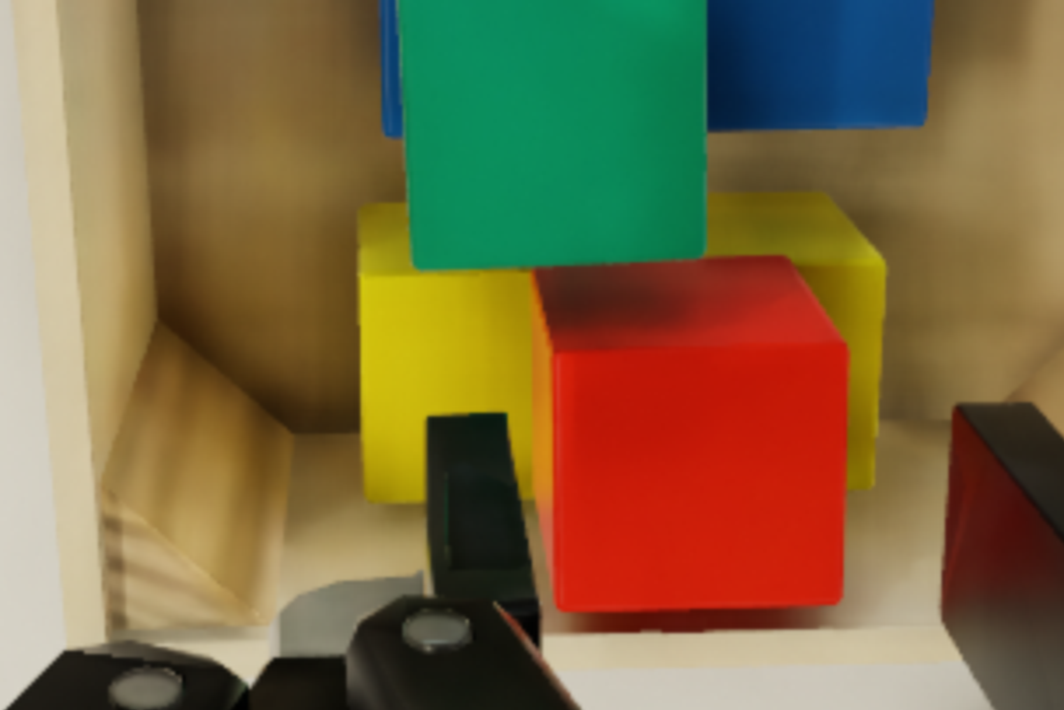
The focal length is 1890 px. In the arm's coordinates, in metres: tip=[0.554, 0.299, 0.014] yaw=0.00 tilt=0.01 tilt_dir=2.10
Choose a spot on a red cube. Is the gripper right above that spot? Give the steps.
Red cube: at (740, 508)
Spot straight below the gripper: (685, 420)
Error right in the image ~ 0.006 m
Error up in the image ~ -0.010 m
Image right, in the arm's axes = (cos(yaw), sin(yaw)) = (cos(0.00), sin(0.00)) = (1.000, 0.000)
Image up, in the arm's axes = (-sin(yaw), cos(yaw)) = (0.000, 1.000)
Move = error right * image right + error up * image up = 0.006 * (1.000, 0.000) + (-0.010) * (0.000, 1.000) = (0.006, -0.010) m
New position = tip + move = (0.554, 0.299) + (0.006, -0.010) = (0.560, 0.289) m
Distance to move = sqrt(0.006**2 + (-0.010)**2) = 0.012 m
Lined up (within 0.02 m)? 0.012 < 0.02, so yes
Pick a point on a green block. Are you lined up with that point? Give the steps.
Green block: at (498, 110)
Spot straight below the gripper: (685, 420)
Error right in the image ~ -0.018 m
Error up in the image ~ 0.031 m
Image right, in the arm's axes = (cos(yaw), sin(yaw)) = (cos(0.00), sin(0.00)) = (1.000, 0.000)
Image up, in the arm's axes = (-sin(yaw), cos(yaw)) = (0.000, 1.000)
Move = error right * image right + error up * image up = -0.018 * (1.000, 0.000) + 0.031 * (0.000, 1.000) = (-0.018, 0.031) m
New position = tip + move = (0.554, 0.299) + (-0.018, 0.031) = (0.536, 0.330) m
Distance to move = sqrt((-0.018)**2 + 0.031**2) = 0.036 m
Lined up (within 0.02 m)? 0.036 >= 0.02, so no
